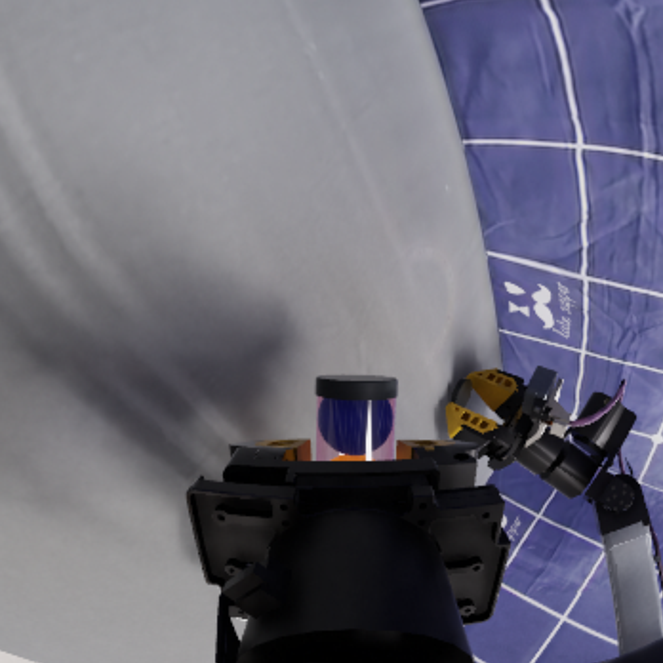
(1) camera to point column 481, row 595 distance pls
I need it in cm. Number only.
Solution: 11.2
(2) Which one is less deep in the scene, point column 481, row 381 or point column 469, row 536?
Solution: point column 469, row 536
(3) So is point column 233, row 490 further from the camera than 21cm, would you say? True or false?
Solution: false
